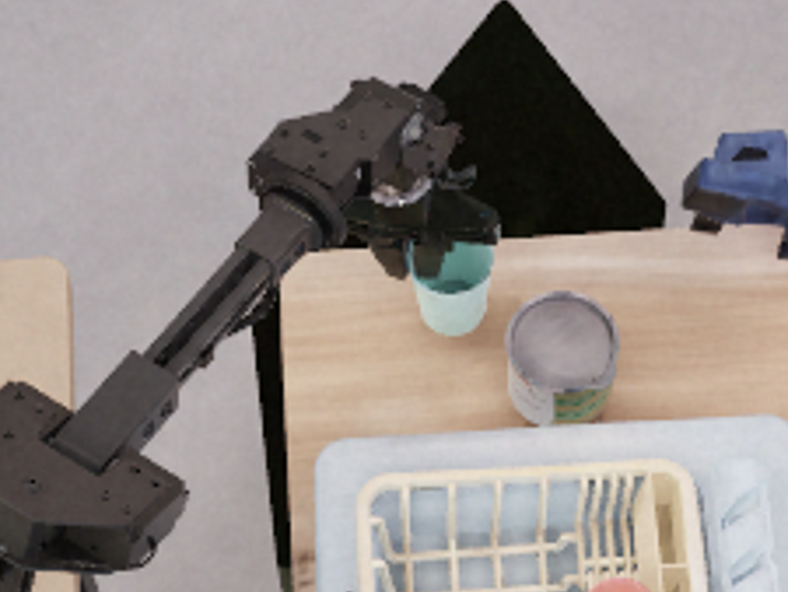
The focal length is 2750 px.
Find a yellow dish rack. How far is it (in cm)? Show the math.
Position in the image: (670, 520)
Edges: (358, 537), (700, 537)
Span in the image = 700 − 358 = 342 px
True span ≈ 18.6 cm
Depth = focal length × true span ÷ span in the image = 2750 × 18.6 ÷ 342 = 149.6 cm
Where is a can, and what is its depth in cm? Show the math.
Position in the image: (579, 408)
Edges: (508, 389), (601, 412)
Span in the image = √((601 − 508)² + (412 − 389)²) = 96 px
True span ≈ 5.7 cm
Depth = focal length × true span ÷ span in the image = 2750 × 5.7 ÷ 96 = 163.3 cm
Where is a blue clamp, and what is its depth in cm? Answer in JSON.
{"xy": [747, 162], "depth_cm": 164.7}
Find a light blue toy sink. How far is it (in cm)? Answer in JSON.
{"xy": [765, 551], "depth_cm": 149.5}
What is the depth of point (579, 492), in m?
1.536
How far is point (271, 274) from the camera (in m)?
1.373
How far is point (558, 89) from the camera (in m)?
2.324
